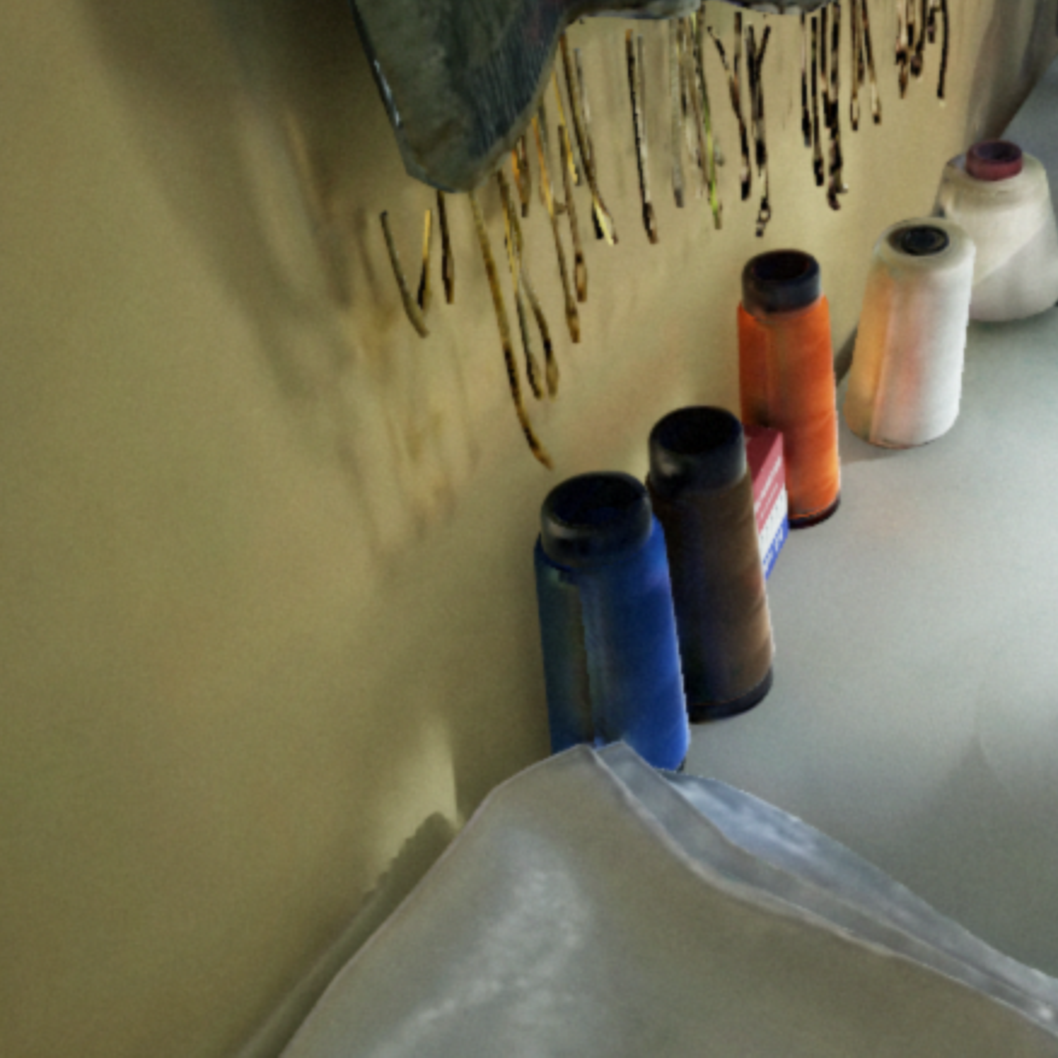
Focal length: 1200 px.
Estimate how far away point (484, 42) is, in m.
0.279
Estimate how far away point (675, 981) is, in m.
0.348
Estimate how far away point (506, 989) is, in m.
0.350
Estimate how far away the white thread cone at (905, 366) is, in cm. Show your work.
Actual span ≈ 11.0 cm
Endpoints: (896, 448), (922, 217)
Span in pixels = √((922 - 896)² + (448 - 217)²) = 232 px
Depth = focal length × actual span / span in pixels = 1200 × 11.0 / 232 = 56.9 cm
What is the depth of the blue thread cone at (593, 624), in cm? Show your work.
Actual span ≈ 4.6 cm
Endpoints: (541, 630), (673, 617)
Span in pixels = √((673 - 541)² + (630 - 617)²) = 133 px
Depth = focal length × actual span / span in pixels = 1200 × 4.6 / 133 = 41.5 cm
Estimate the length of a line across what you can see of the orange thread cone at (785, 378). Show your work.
Actual span ≈ 13.0 cm
Endpoints: (778, 248), (795, 528)
Span in pixels = √((795 - 778)² + (528 - 248)²) = 281 px
